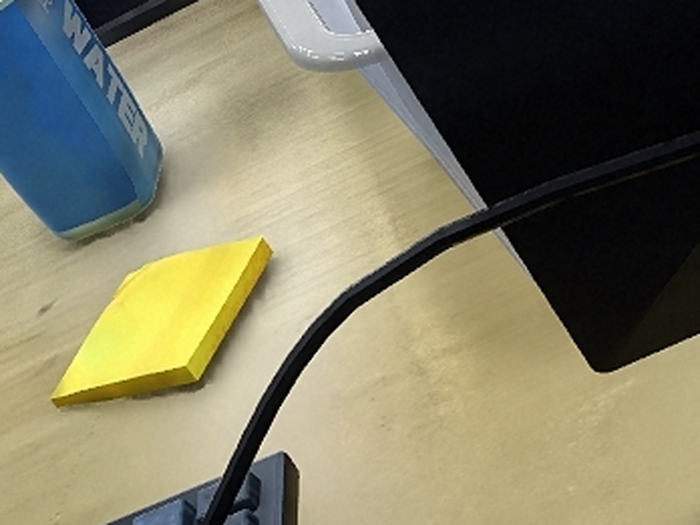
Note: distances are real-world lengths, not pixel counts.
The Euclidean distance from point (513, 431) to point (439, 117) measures 226 millimetres.
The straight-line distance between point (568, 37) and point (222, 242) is 449 millimetres.
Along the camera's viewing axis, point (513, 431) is 864 millimetres out.
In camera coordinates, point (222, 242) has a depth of 1067 millimetres.
